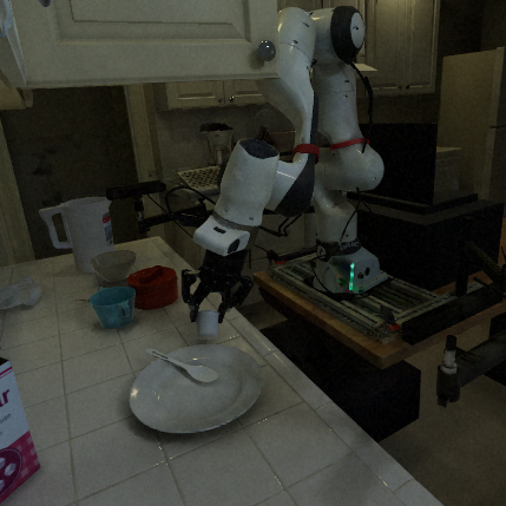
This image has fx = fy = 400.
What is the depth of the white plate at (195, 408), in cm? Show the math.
Real size ≈ 20.7 cm
Edges: (131, 388), (261, 388)
Size in the image = 261 − 131 = 130 px
Distance = focal length × real size / size in the image = 400 × 20.7 / 130 = 63.7 cm
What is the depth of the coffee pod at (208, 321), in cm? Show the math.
Real size ≈ 5.6 cm
Edges: (208, 310), (208, 339)
Size in the image = 339 − 310 = 29 px
Distance = focal length × real size / size in the image = 400 × 5.6 / 29 = 77.2 cm
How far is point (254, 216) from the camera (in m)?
0.68
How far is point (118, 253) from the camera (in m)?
1.19
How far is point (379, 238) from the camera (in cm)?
126.5
